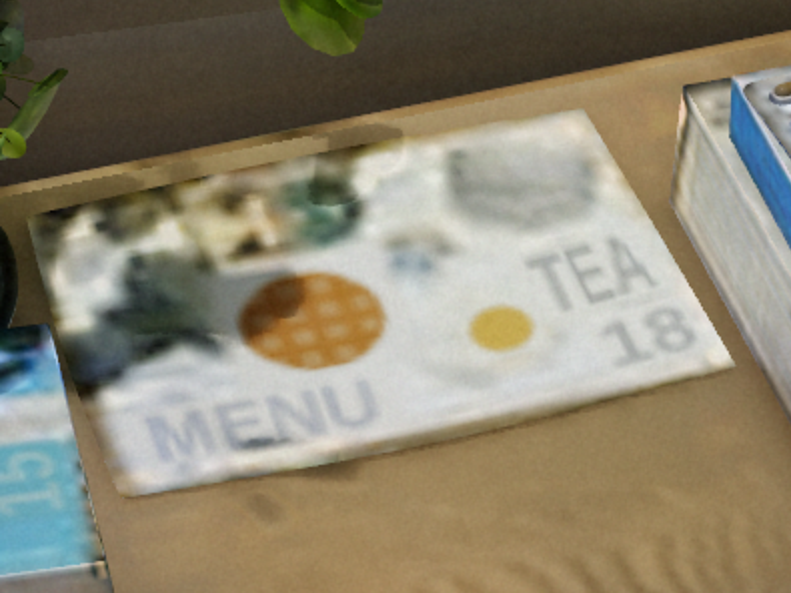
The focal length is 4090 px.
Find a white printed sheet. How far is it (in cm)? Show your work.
Position in the image: (307, 367)
Edge pixels: (66, 362), (660, 237)
Size in pixels = sqrt((660 - 66)**2 + (362 - 237)**2) = 607 px
Real size ~ 21.6 cm
Depth = focal length * real size / size in pixels = 4090 * 21.6 / 607 = 145.5 cm
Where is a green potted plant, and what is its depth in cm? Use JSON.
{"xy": [331, 21], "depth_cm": 142.0}
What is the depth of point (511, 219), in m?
1.449
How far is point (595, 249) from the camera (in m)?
1.438
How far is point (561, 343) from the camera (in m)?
1.398
